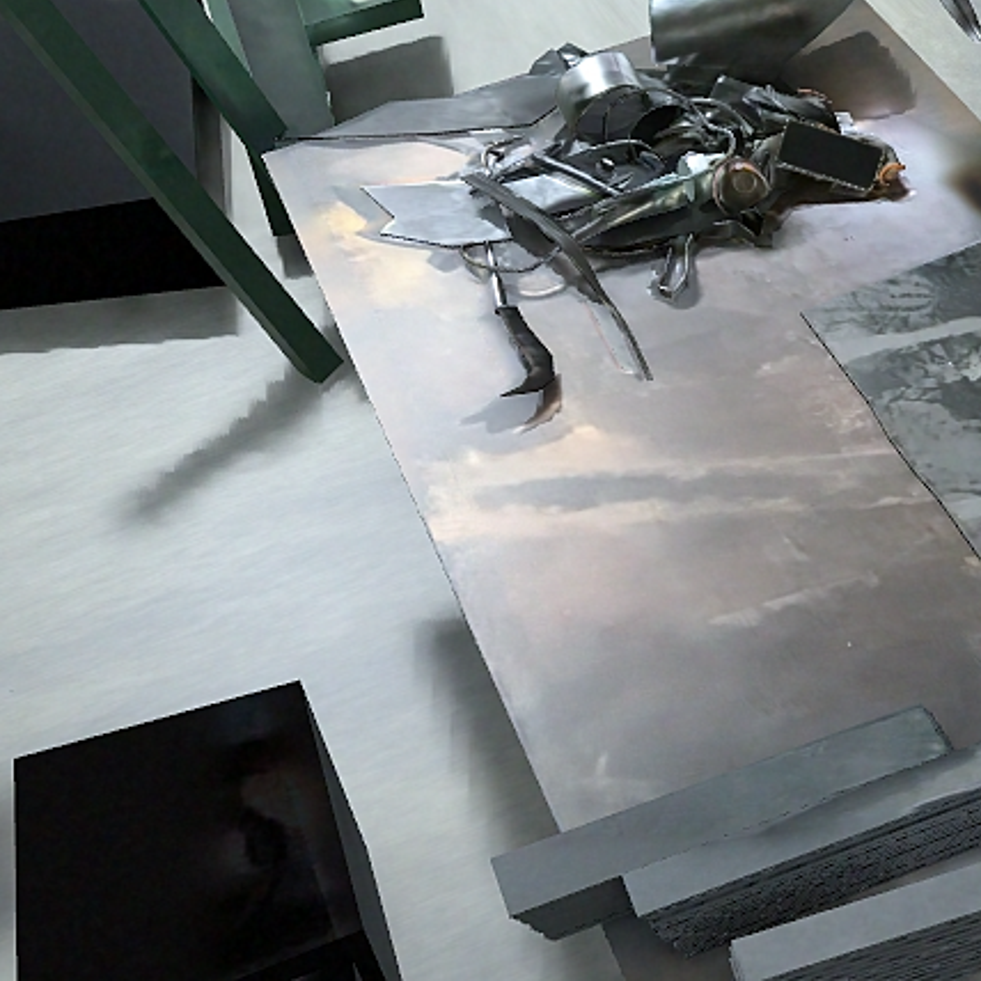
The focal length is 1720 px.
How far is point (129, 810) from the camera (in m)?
2.17
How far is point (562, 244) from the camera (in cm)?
247.1
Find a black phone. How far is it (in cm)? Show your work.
Position in the image: (846, 166)
Endpoints: (781, 139), (877, 170)
Size in the image = √((877 - 781)² + (170 - 139)²) = 101 px
Actual size ≈ 15.0 cm
Depth = focal length × actual size / size in the image = 1720 × 15.0 / 101 = 255.4 cm
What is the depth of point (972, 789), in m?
1.78
